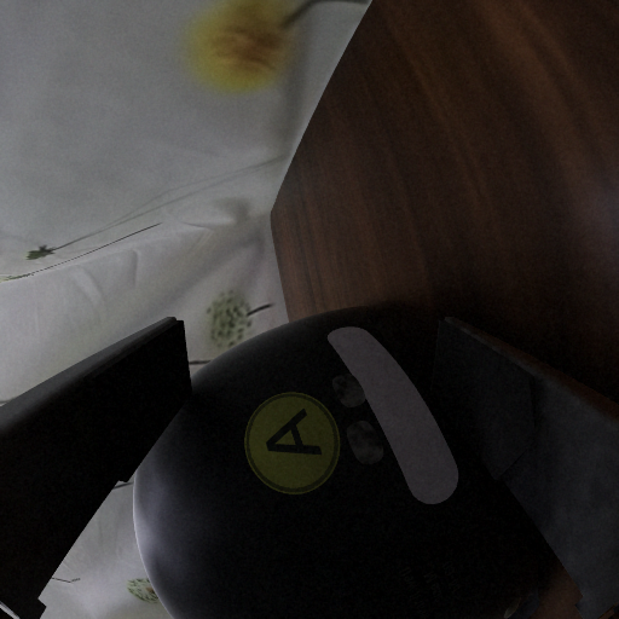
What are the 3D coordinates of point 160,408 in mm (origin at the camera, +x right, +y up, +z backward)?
(-43, -29, -79)

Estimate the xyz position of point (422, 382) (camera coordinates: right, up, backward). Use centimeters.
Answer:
(5.2, -3.4, -13.3)

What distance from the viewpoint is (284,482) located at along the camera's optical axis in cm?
6.6

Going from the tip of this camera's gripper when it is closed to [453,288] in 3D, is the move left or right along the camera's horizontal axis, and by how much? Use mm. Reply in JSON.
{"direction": "right", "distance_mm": 52}

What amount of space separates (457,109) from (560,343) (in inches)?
3.03

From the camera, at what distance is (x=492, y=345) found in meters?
0.070

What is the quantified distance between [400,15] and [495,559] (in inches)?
7.43

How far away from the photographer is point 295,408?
8.1 centimetres

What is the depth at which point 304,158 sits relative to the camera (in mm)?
230

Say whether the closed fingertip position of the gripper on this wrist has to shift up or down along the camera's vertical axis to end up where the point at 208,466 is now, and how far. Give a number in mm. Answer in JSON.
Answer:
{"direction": "down", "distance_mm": 26}

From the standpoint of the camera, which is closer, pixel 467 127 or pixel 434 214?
pixel 467 127

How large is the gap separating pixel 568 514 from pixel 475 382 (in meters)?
0.044

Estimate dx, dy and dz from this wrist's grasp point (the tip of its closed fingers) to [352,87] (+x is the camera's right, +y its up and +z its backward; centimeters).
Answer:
(2.2, 13.4, -2.8)

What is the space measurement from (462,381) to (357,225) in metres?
0.112

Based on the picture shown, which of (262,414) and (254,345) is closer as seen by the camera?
(262,414)

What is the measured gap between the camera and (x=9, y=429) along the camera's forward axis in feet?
0.093

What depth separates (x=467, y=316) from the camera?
0.098 meters

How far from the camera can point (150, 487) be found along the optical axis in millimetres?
81

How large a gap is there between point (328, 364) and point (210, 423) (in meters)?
0.040

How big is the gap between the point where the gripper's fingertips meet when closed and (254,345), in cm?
2.7

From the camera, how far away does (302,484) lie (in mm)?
66

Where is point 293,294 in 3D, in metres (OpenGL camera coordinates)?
(-0.020, 0.018, -0.368)

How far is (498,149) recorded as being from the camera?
0.220 feet
